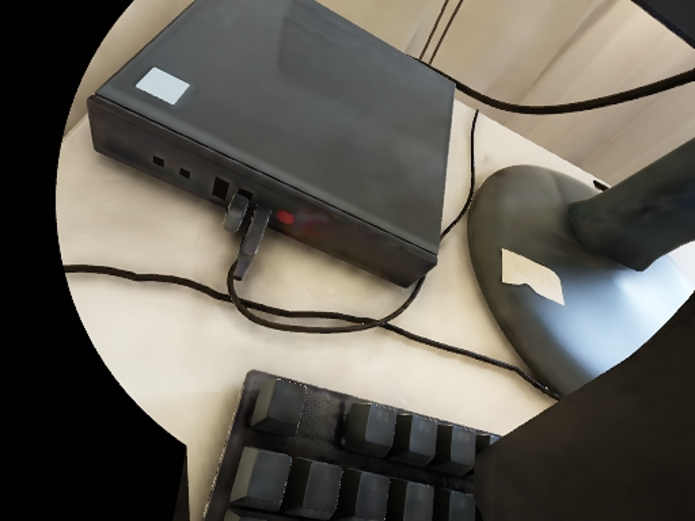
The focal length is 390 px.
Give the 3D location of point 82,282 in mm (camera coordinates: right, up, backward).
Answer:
(-113, -9, -166)

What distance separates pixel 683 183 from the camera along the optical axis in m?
0.253

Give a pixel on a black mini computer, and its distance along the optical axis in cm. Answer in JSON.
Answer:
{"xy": [204, 88], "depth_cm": 19.9}

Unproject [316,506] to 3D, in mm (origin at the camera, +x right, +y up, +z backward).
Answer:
(-10, -83, -132)

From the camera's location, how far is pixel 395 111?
25.8 cm

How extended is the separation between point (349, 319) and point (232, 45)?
0.555 feet

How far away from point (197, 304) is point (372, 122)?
0.149 meters

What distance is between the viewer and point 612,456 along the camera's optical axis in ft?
0.166

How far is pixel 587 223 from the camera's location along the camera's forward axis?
0.306 metres

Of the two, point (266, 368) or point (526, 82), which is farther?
point (526, 82)

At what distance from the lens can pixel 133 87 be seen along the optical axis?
18.1 centimetres

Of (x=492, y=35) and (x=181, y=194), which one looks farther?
(x=492, y=35)

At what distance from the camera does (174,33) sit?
21.0 cm

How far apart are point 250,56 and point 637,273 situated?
33.6 centimetres

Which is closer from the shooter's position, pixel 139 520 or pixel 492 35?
pixel 139 520

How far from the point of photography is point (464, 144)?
34.0cm

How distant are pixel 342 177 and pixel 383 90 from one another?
9.4cm

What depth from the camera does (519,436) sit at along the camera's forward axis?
2.94 inches
